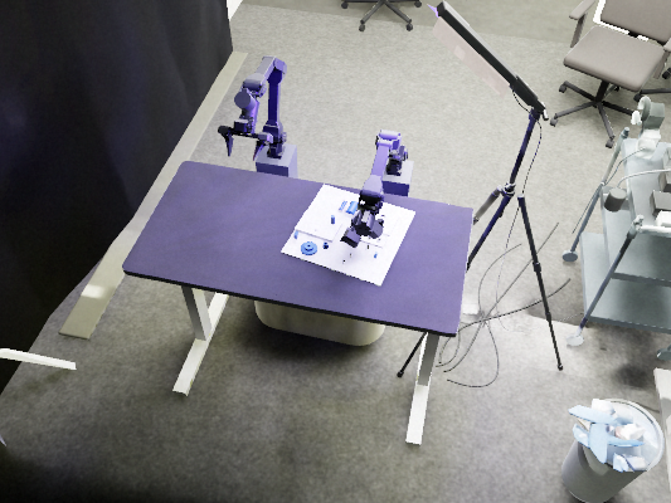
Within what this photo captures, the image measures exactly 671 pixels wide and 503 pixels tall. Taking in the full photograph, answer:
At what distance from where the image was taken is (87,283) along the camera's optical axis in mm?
3281

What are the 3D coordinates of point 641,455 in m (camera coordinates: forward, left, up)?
(2.251, -1.088, -0.728)

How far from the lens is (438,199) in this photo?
12.130ft

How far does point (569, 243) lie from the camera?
348.2cm

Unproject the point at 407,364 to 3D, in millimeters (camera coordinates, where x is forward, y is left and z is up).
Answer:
(2881, -326, -512)

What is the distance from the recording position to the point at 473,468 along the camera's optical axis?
2662 mm

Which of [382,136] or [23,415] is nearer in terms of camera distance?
[382,136]

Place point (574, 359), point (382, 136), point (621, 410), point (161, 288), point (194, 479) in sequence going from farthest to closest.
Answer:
point (161, 288) → point (574, 359) → point (194, 479) → point (621, 410) → point (382, 136)

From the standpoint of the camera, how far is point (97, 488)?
102.33 inches

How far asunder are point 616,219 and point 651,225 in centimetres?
42.2

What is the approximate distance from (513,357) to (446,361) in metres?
0.321

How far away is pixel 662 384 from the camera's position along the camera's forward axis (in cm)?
289.5

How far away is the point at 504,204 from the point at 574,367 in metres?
1.060

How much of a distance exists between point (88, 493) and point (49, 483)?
175 millimetres

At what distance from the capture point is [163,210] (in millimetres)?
2429

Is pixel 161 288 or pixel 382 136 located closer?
pixel 382 136

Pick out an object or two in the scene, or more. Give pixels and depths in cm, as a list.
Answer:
- light stand (486,68): 186.6 cm
- waste (601,424): 227.2 cm
- white bar (30,359): 278.1 cm

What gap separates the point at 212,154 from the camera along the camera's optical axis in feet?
12.929
